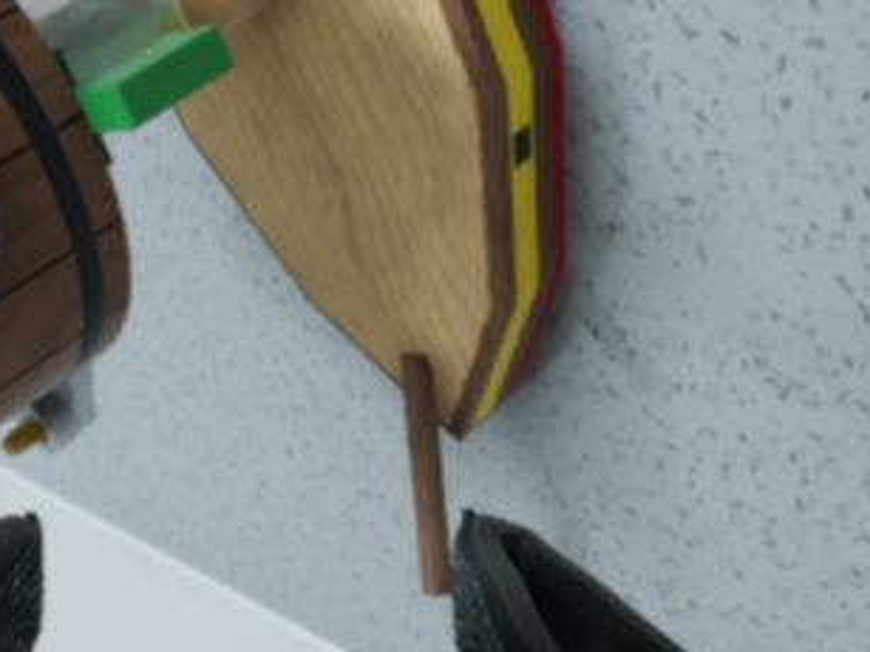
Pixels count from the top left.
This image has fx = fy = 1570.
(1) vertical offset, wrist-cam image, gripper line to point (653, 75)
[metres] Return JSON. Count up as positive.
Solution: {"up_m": 0.042}
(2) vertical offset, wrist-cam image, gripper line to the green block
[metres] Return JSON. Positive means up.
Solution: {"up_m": 0.049}
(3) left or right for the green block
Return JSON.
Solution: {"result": "left"}
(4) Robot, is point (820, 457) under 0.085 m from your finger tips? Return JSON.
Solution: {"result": false}
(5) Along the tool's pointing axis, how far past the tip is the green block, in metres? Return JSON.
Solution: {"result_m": 0.091}
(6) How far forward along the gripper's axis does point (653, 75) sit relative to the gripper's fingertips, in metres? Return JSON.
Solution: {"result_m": 0.150}
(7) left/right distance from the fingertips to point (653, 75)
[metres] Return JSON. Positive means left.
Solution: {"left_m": -0.080}
